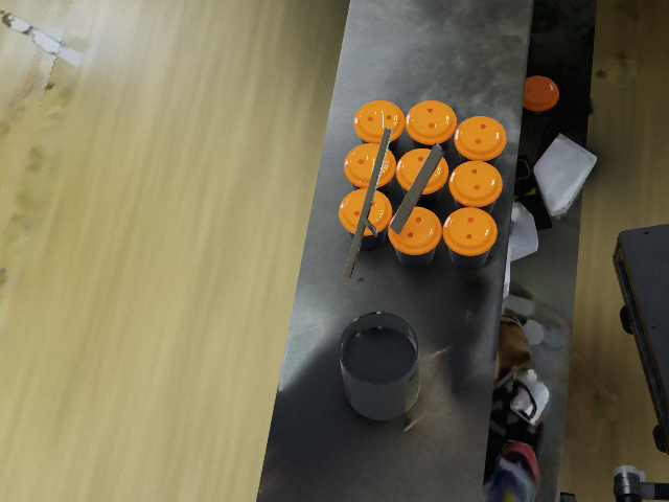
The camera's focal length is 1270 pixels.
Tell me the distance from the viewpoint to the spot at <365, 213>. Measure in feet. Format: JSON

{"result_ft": 7}

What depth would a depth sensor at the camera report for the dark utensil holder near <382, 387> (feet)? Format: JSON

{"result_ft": 6}

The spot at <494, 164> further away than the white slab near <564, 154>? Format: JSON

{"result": false}

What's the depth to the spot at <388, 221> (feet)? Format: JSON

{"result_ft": 7}

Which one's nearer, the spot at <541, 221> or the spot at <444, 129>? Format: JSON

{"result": "spot at <444, 129>"}

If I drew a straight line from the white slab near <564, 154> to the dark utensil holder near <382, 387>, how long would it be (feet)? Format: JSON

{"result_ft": 3}

